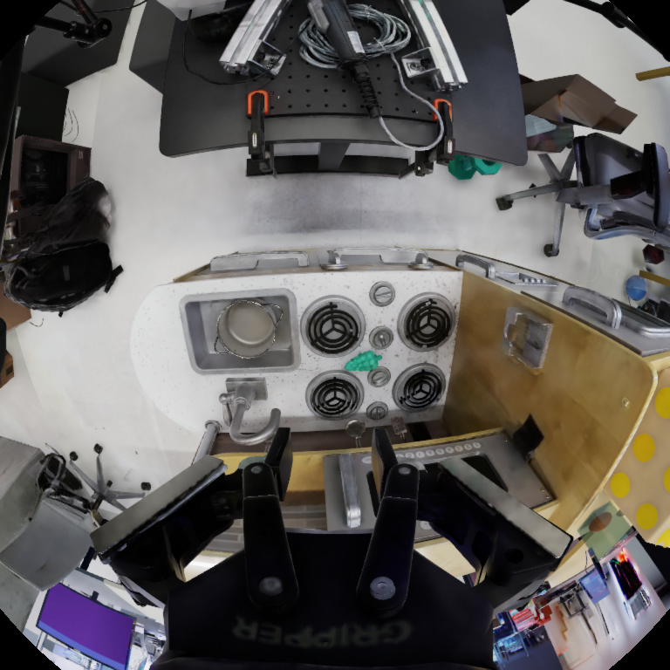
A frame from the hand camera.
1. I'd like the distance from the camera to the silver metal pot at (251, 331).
26.3 inches
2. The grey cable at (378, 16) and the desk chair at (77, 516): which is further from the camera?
the desk chair
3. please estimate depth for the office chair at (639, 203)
22.3 inches
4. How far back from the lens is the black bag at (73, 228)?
28.2 inches
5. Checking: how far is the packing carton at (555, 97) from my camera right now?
17.5 inches
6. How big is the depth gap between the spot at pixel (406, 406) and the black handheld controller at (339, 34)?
17.0 inches
